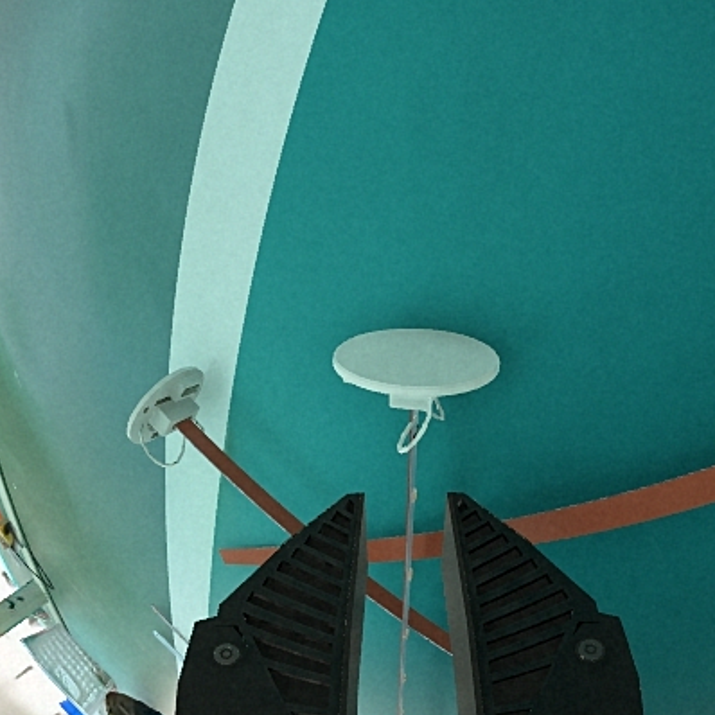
Depth to the led strip near (412, 376), please. Tell me briefly.
The camera is 10.8 centimetres from the led strip near (412, 376).
Depth to the point at (516, 692), please. Tell me briefly.
The camera is 6.5 centimetres from the point at (516, 692).
Depth to the point at (326, 645), please. Tell me briefly.
The camera is 7.7 centimetres from the point at (326, 645).
Depth to the white plastic basket near (56, 663), please. Tell me briefly.
The camera is 79.3 centimetres from the white plastic basket near (56, 663).
